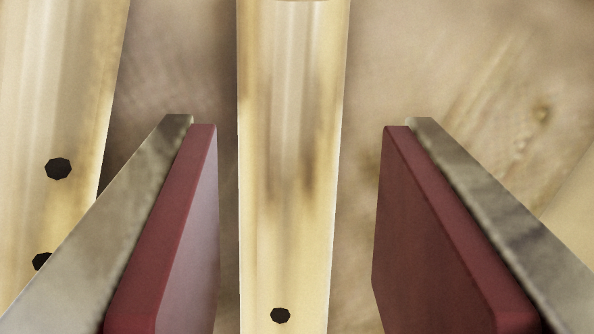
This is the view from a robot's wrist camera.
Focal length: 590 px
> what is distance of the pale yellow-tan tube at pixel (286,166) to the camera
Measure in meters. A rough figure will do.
0.08
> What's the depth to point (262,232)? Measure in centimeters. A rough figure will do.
9
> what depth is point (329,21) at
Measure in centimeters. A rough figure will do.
7
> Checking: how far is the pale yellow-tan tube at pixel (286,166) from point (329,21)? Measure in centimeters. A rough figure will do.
2
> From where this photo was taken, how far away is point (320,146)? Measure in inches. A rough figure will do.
3
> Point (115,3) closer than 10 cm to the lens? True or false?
True
